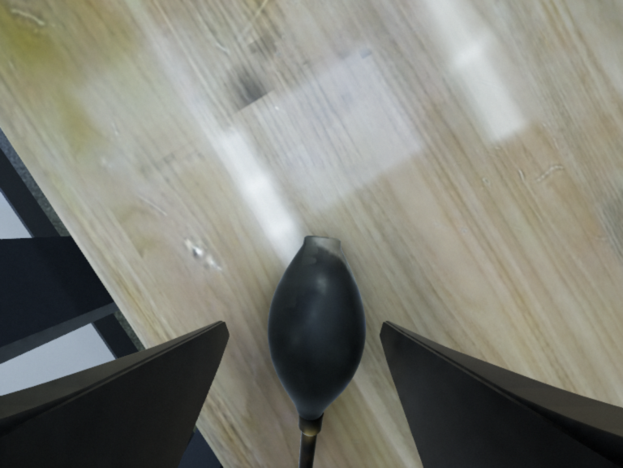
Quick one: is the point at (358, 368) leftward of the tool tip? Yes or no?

No

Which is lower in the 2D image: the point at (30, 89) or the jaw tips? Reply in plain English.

In the 2D image, the jaw tips appear lower than the point at (30, 89).

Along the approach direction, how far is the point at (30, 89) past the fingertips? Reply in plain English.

Close to 97mm.

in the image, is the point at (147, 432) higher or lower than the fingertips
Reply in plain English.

The point at (147, 432) is lower in the image.

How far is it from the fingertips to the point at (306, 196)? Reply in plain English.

About 79mm.

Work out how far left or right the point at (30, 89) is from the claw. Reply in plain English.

Something like 172mm to the left.

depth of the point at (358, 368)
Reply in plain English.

Depth: 146mm.

